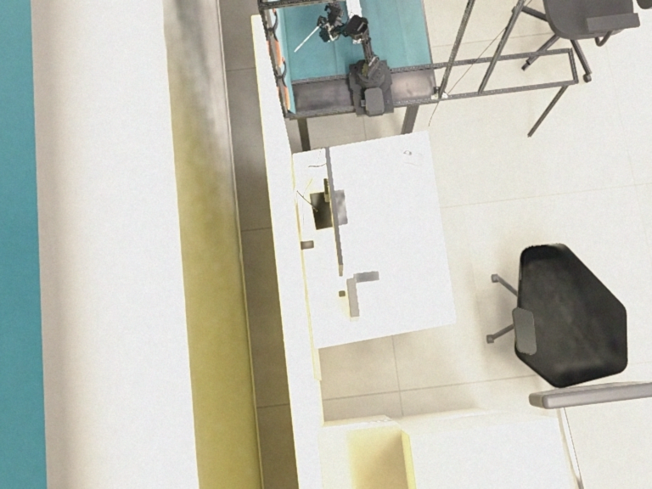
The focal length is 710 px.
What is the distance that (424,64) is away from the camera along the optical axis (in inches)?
137.23

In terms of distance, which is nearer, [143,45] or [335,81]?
[143,45]

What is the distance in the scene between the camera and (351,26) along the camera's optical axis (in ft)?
9.968

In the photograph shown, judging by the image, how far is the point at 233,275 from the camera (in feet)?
12.047

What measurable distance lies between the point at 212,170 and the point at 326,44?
85.1 cm

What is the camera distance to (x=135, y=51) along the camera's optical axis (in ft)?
6.879

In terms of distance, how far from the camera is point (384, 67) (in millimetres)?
3450

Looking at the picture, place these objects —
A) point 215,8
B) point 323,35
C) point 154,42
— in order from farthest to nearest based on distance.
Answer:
point 215,8
point 323,35
point 154,42

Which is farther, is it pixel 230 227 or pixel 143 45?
pixel 230 227

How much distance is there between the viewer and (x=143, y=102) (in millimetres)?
2118

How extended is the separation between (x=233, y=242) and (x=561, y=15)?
2.134 metres

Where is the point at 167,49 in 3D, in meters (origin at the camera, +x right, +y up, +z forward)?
(-0.579, 0.713, 2.598)

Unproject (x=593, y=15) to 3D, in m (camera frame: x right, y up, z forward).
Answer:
(1.431, 1.222, 3.793)

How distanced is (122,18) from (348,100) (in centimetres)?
162.4

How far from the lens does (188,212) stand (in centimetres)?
262.2

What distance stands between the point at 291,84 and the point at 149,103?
1367mm

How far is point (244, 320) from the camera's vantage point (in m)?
3.870
